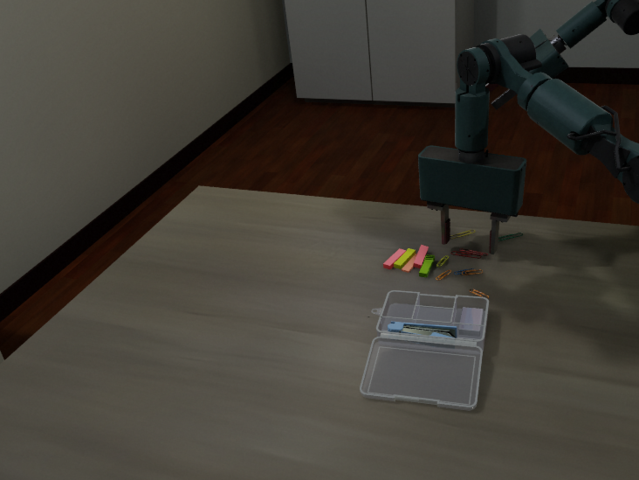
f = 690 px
The z-distance from the camera to the spot at 307,297 is 1057 mm.
Measured from the camera, the spot at 35,186 is 2497 mm away.
The 3D distance between the spot at 307,297 and the spot at 46,334 comes to 399 mm.
From the camera's viewpoint, the farther of the spot at 46,334 and the clear plastic compartment box at 424,377 is the spot at 46,334.
The spot at 41,198 and the clear plastic compartment box at 424,377 are 2043 mm apart.
In camera coordinates, the spot at 553,449 has a depth of 764 mm.
Of the spot at 17,203 and the spot at 174,422, the one nearer the lens is the spot at 174,422.
The distance from the spot at 174,422 to the spot at 17,203 is 1833 mm.
